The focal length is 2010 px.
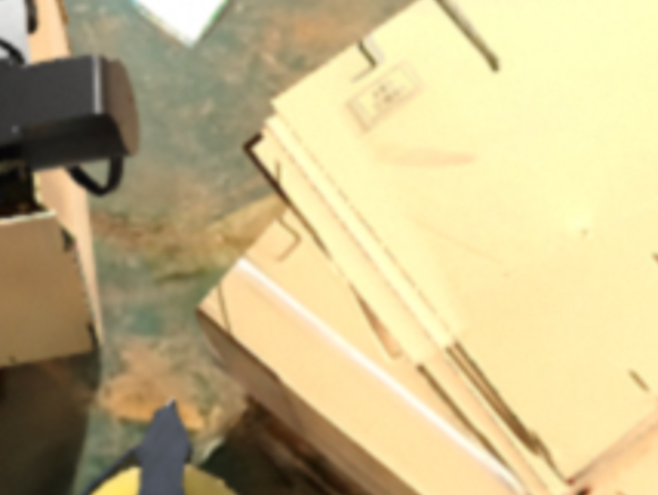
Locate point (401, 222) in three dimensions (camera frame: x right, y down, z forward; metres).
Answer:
(0.049, -0.017, 1.368)

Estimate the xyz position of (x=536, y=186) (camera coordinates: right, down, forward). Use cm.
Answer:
(14.2, -4.2, 137.4)

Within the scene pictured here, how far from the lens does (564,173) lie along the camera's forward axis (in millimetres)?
1376

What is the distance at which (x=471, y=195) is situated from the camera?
54.03 inches

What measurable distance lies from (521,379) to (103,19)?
0.569 meters

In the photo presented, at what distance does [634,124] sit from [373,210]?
192mm

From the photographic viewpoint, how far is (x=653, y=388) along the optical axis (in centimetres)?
133.0

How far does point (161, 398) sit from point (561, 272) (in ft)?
1.328

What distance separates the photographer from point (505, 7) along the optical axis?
1.414 m

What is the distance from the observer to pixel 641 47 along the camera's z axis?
1.404 meters

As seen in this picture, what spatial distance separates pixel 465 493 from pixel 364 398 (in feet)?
0.308

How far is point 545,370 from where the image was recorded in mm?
1334

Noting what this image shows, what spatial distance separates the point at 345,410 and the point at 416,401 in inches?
1.89

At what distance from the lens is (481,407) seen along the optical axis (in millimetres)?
1349

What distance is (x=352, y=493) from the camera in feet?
5.216

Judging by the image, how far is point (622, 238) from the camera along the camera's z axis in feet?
4.468

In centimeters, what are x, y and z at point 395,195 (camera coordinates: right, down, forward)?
(4.5, -3.6, 137.4)

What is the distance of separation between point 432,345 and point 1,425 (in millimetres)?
422
